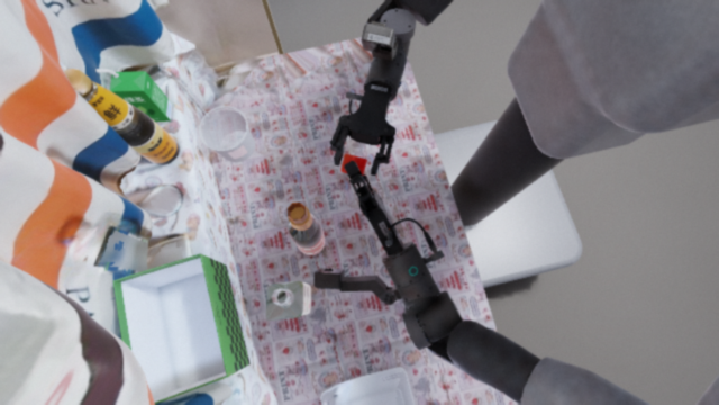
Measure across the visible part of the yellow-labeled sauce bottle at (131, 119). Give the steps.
Real size: about 5.1 cm
Edge pixels: (119, 134), (140, 110)
Apparent size = sqrt((140 - 119)^2 + (134 - 110)^2) = 32 px
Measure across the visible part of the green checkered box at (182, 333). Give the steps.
Real size: about 18.9 cm
Edge pixels: (162, 265), (199, 388)
Apparent size = sqrt((199 - 162)^2 + (388 - 265)^2) = 128 px
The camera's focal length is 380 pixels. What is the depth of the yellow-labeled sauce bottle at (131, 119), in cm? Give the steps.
Distance from the camera = focal length * real size / apparent size = 380 * 5.1 / 32 = 60.6 cm
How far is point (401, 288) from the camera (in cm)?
55.7
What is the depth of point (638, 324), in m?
1.242
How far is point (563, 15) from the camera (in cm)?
37.5
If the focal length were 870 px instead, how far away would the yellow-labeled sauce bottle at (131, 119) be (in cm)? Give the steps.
Distance from the camera = focal length * real size / apparent size = 870 * 5.1 / 32 = 138.7 cm
